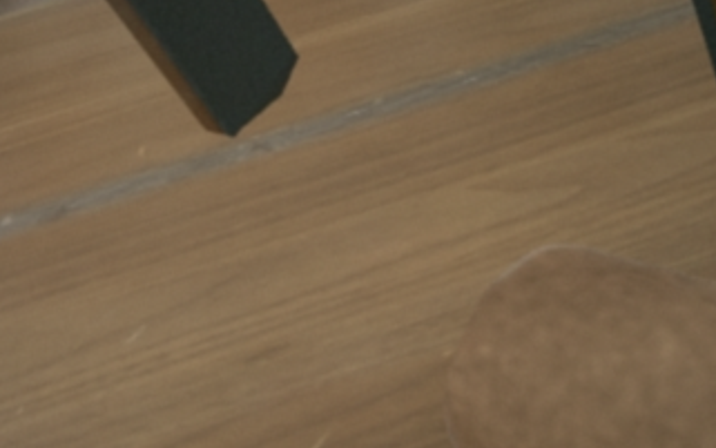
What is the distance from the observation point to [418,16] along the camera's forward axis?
53.5 cm

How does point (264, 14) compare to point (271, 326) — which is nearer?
point (264, 14)

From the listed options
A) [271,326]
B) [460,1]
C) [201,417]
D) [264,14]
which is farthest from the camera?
[460,1]

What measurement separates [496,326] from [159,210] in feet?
0.728

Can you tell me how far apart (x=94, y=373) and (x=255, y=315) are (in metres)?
0.052

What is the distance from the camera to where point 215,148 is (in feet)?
1.521

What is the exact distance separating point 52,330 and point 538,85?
0.206 m

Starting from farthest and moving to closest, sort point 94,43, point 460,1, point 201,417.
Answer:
point 94,43, point 460,1, point 201,417

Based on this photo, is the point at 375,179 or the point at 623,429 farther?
the point at 375,179

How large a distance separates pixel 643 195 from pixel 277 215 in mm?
125

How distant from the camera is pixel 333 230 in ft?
1.280

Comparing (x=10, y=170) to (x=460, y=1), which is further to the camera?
(x=460, y=1)

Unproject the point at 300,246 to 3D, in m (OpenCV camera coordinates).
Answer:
(-0.020, 0.007, 0.386)

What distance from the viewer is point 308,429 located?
1.008 feet

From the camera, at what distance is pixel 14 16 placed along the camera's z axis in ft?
2.209

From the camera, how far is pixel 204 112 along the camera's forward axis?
0.198m

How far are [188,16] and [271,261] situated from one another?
0.660 feet

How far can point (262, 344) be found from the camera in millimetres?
344

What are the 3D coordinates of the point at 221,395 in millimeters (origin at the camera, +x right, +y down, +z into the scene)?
(-39, 49, 327)

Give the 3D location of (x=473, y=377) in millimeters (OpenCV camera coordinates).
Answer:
(23, 31, 233)

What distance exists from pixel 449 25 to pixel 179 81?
33.9 cm

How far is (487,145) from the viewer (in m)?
0.417

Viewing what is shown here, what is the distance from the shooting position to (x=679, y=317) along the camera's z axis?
21.6 cm
